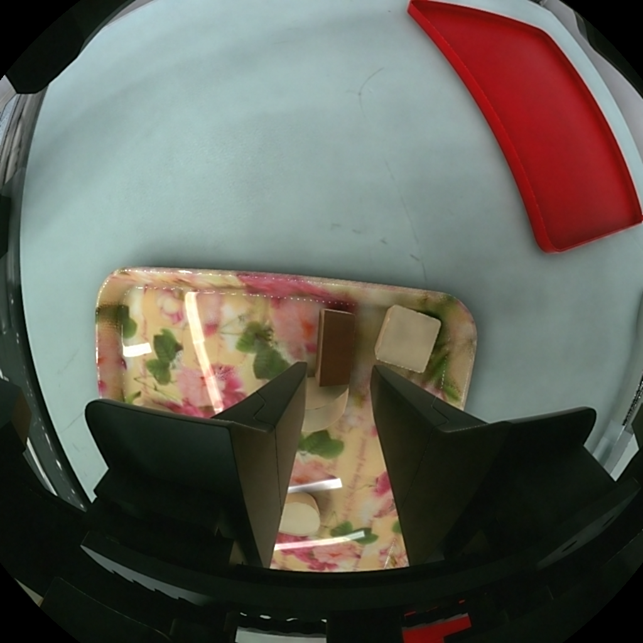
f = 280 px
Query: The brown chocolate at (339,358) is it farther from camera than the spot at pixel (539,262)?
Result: No.
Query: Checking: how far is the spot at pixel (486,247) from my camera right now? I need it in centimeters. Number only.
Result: 14.3
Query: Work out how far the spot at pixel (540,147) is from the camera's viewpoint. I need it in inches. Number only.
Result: 5.3
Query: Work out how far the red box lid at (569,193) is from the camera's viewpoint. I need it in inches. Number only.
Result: 5.5
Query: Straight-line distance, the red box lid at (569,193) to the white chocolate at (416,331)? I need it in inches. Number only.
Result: 7.3
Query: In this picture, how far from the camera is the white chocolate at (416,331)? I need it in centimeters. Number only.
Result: 12.8
